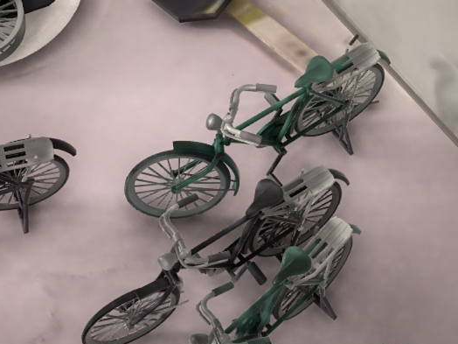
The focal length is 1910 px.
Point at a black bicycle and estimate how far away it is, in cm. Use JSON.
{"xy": [262, 215], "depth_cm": 110.1}
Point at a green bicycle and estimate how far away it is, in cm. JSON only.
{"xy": [318, 66], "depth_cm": 112.7}
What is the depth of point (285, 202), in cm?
110.5
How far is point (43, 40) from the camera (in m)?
1.24
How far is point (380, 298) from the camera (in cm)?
115.9
